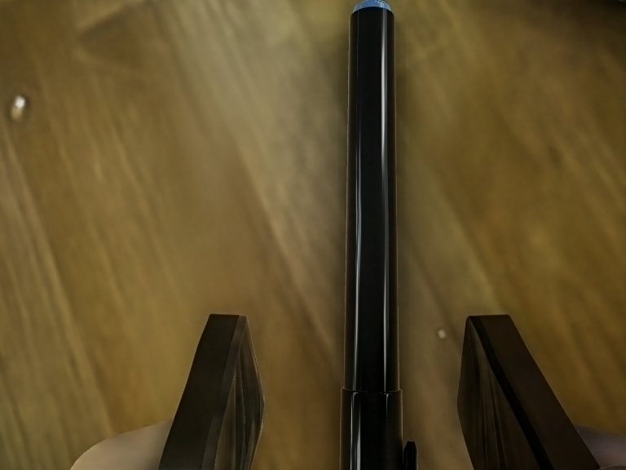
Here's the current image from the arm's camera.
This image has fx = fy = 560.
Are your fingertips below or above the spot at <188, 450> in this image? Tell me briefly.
In the image, the fingertips are above the spot at <188, 450>.
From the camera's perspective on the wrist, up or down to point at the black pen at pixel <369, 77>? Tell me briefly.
Needs to go up.
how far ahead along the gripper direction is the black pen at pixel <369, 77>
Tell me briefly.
Around 39 mm to go.
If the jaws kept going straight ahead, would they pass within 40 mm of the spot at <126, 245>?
Nope.
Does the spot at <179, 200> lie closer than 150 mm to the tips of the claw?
Yep.
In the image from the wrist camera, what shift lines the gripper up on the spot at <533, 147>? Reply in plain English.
Needs 40 mm right and 32 mm up to point at the spot at <533, 147>.
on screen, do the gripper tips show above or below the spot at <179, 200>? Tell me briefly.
The gripper tips appear below the spot at <179, 200> in the camera image.
